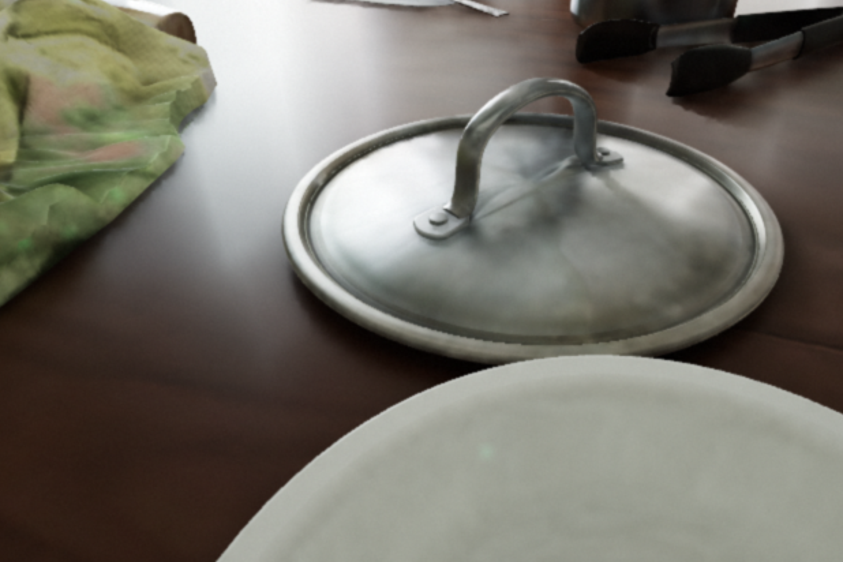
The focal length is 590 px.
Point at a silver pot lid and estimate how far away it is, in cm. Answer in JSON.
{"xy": [527, 190], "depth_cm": 23.1}
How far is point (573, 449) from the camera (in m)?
0.120
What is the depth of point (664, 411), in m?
0.118
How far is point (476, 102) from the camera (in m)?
0.354
